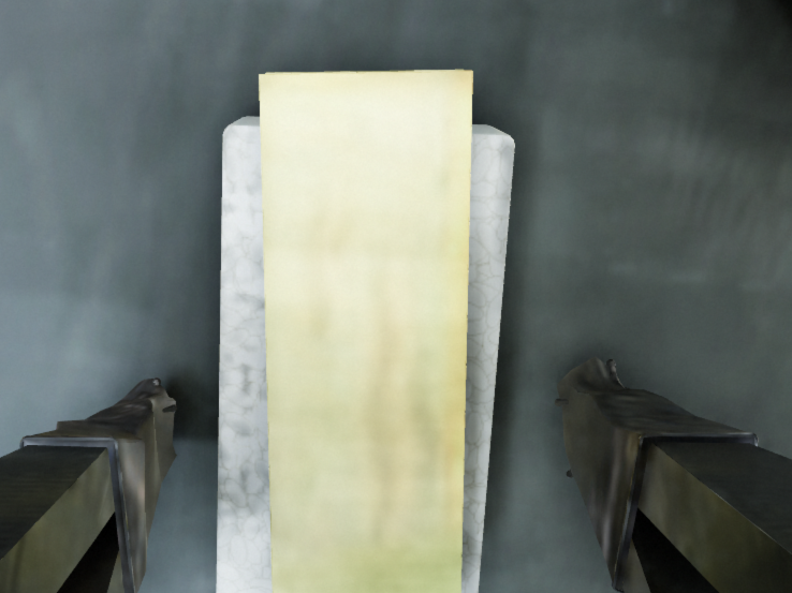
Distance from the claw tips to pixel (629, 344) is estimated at 4.2 cm.
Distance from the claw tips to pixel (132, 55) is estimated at 6.1 cm.
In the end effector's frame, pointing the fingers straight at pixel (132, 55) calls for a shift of 3.5 cm left and 4.4 cm up.
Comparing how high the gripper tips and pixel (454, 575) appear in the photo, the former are higher.
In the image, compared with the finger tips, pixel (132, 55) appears higher.
